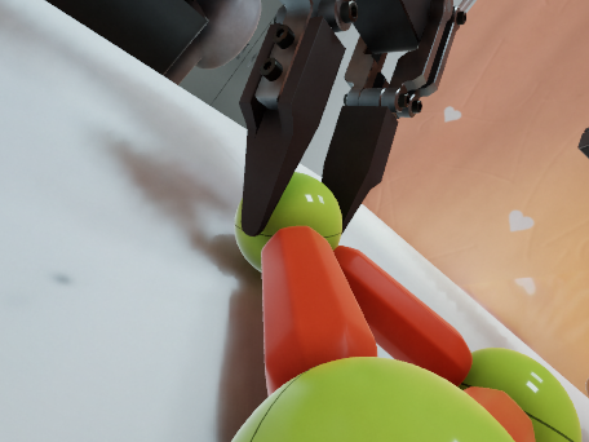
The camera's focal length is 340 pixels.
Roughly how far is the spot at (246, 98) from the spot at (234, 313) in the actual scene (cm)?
Just about 5.7cm.

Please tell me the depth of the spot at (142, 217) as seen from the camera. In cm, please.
Roughly 9.6cm from the viewpoint.

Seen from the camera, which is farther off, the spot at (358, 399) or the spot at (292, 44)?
My answer is the spot at (292, 44).

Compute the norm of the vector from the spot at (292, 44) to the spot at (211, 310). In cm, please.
7.0cm

